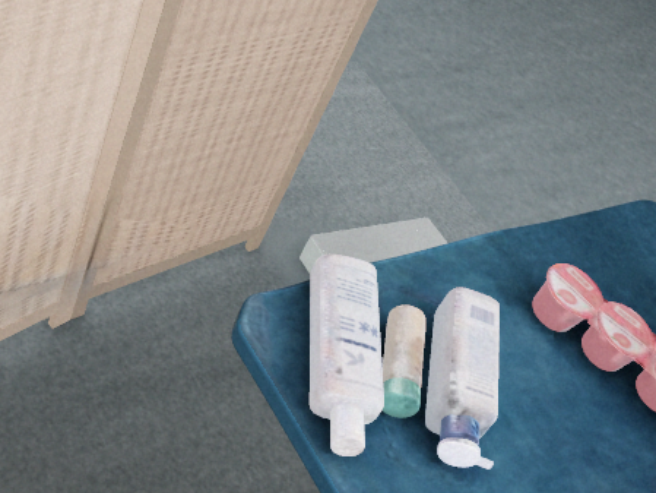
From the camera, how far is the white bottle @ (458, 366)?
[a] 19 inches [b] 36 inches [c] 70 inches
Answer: b
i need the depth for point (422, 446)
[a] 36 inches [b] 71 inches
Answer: a
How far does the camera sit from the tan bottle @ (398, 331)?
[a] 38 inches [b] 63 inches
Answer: a
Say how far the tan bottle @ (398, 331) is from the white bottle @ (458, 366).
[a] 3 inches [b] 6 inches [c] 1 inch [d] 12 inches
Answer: a
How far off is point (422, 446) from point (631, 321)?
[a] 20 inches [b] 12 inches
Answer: b
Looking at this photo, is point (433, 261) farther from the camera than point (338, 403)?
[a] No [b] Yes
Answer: b
